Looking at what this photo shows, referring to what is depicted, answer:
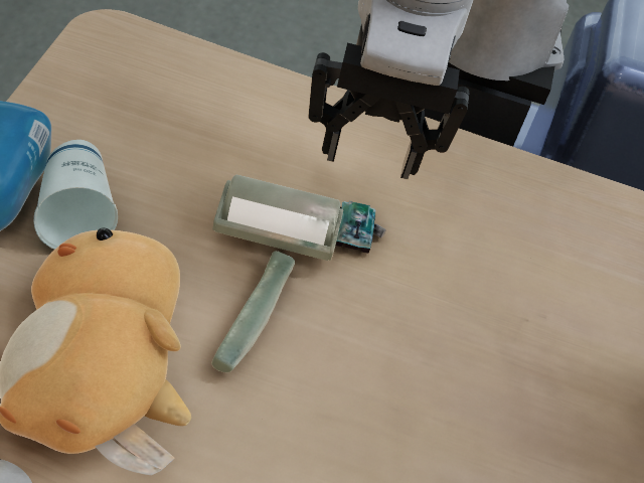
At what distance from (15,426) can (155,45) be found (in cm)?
52.0

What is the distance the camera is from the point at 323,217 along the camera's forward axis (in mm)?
941

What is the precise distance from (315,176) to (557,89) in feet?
1.62

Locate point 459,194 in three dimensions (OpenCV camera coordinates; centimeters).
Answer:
(14.2, -4.8, 106.7)

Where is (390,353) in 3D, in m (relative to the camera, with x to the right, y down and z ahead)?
(0.061, 0.099, 0.915)

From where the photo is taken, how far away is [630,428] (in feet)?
2.98

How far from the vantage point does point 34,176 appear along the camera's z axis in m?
0.94

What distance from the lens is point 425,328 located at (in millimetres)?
941

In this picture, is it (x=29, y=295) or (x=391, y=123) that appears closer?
(x=29, y=295)

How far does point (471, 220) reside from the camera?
1.04m

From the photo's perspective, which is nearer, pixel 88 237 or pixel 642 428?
pixel 88 237

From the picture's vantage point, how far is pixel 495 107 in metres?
1.20

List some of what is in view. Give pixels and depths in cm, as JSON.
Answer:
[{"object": "small teal block", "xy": [359, 227], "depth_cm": 97.9}, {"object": "paper cup", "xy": [69, 166], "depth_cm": 91.0}]

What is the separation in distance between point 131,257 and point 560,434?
1.297 feet

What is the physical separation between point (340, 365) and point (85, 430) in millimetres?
240

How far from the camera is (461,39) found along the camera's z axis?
1168 millimetres

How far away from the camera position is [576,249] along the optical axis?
104.4cm

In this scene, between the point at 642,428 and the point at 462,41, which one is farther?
the point at 462,41
